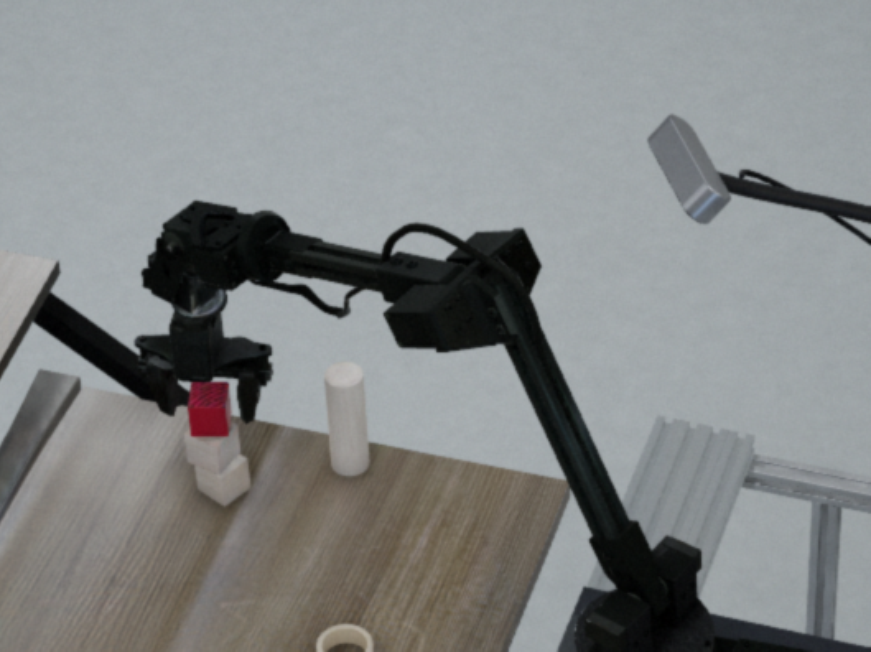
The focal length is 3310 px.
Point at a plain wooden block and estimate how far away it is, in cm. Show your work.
Location: (206, 481)
Edges: (199, 489), (250, 474)
Size in pixels = √((250 − 199)² + (489 − 474)²) = 53 px
True size ≈ 4.1 cm
Depth = focal length × true size / size in pixels = 3310 × 4.1 / 53 = 256.1 cm
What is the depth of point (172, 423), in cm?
259.0
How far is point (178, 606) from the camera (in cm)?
243.6
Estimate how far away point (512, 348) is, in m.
2.185
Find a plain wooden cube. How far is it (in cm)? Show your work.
Location: (196, 451)
Edges: (186, 452), (240, 446)
Size in pixels = √((240 − 186)² + (452 − 446)²) = 54 px
True size ≈ 4.1 cm
Depth = focal length × true size / size in pixels = 3310 × 4.1 / 54 = 251.3 cm
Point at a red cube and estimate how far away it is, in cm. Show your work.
Location: (209, 410)
Edges: (188, 409), (230, 409)
Size in pixels = 230 − 188 = 42 px
True size ≈ 3.2 cm
Depth = focal length × true size / size in pixels = 3310 × 3.2 / 42 = 252.2 cm
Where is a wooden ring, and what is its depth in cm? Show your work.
Location: (364, 642)
Edges: (317, 638), (372, 638)
Size in pixels = 372 − 317 = 55 px
True size ≈ 3.9 cm
Depth = focal length × true size / size in pixels = 3310 × 3.9 / 55 = 234.7 cm
